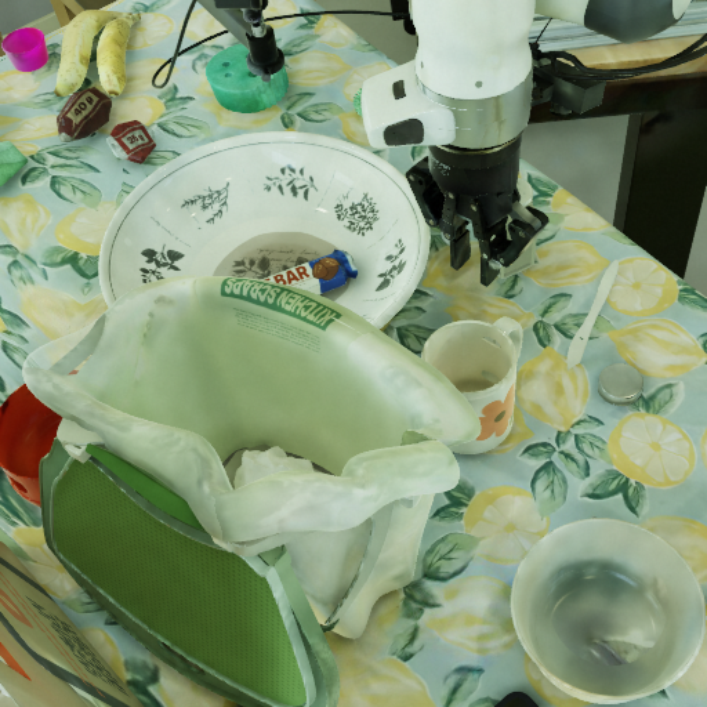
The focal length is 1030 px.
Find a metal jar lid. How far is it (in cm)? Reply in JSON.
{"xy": [619, 384], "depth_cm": 96.4}
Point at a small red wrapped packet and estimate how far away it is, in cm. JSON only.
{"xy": [130, 144], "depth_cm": 122.0}
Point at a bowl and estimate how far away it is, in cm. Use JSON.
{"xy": [640, 609], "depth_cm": 84.0}
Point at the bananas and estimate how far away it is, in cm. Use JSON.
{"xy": [79, 65], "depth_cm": 131.2}
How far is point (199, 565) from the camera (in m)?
0.720
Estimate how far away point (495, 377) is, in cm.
96.2
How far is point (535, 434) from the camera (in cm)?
95.5
